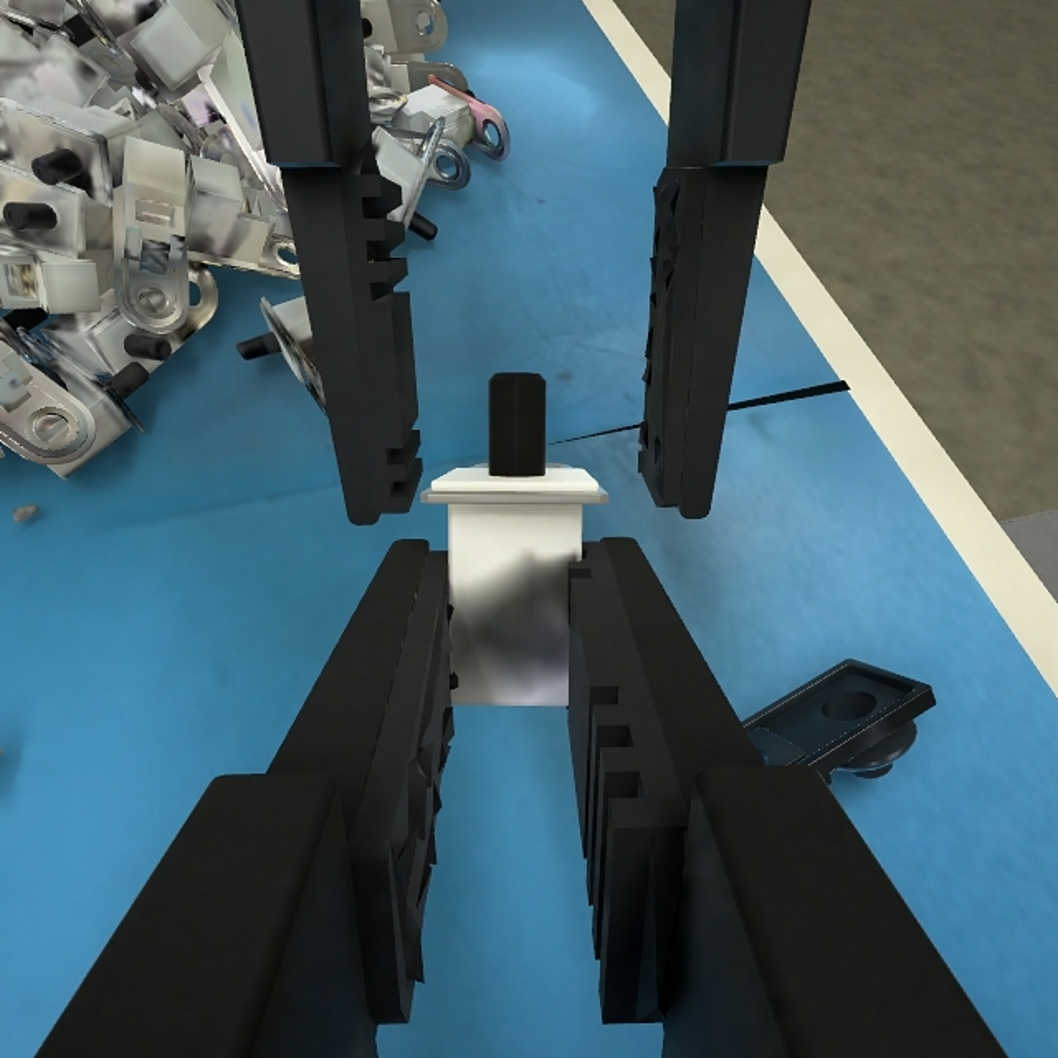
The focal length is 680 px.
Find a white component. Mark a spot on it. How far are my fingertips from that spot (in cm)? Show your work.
Where the fingertips would meet: at (515, 609), depth ≈ 7.2 cm
White component: at (509, 576), depth ≈ 6.4 cm
Ahead = object depth − fingertip depth = 6.4 − 7.2 = -0.8 cm
Right of the fingertips ≈ 0.0 cm
Down from the fingertips ≈ -0.4 cm
Straight-line distance = √(ahead² + right² + down²) = √((-0.8)² + 0.0² + (-0.4)²) = 0.9 cm
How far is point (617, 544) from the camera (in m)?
0.068
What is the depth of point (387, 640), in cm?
5.2
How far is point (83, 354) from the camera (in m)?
0.174
